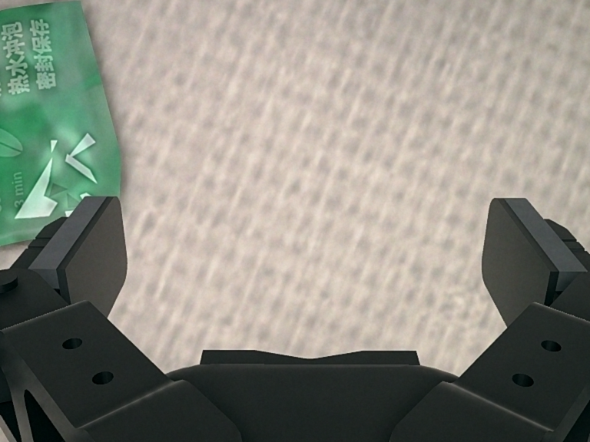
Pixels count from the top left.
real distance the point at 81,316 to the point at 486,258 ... 97 millimeters
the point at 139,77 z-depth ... 248 millimeters
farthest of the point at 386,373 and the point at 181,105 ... the point at 181,105
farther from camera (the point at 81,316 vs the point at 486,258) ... the point at 486,258
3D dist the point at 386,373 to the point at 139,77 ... 193 millimeters
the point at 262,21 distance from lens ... 252 millimeters
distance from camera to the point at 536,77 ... 259 millimeters
